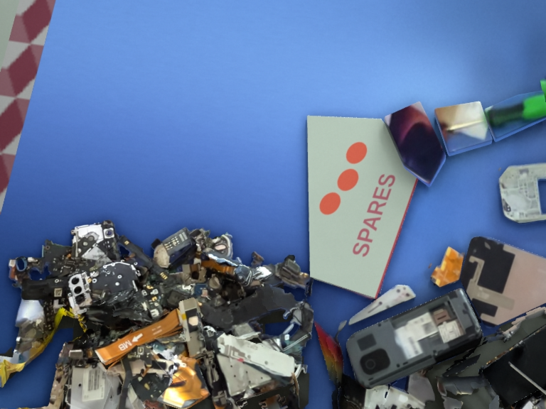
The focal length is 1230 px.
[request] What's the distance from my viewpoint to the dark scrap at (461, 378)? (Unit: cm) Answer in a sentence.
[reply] Looking through the camera, the dark scrap at (461, 378) is about 103.3 cm away.
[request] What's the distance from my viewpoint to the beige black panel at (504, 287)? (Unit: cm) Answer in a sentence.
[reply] Looking through the camera, the beige black panel at (504, 287) is about 108.3 cm away.
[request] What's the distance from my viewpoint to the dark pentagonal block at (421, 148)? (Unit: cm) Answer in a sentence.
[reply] Looking through the camera, the dark pentagonal block at (421, 148) is about 110.8 cm away.
